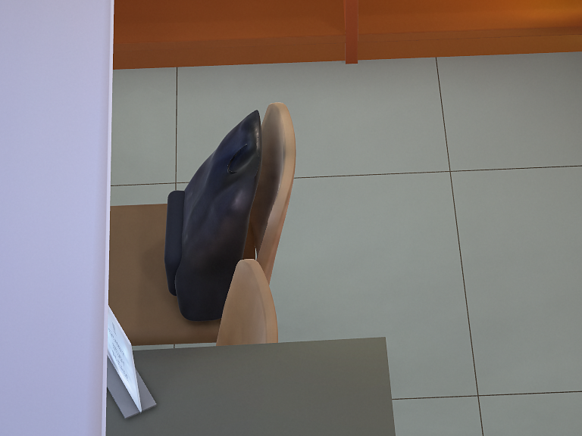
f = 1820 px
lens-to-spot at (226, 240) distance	13.7ft
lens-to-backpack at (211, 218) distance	13.7ft
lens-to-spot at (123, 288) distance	14.5ft
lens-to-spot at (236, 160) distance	13.8ft
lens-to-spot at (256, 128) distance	13.8ft
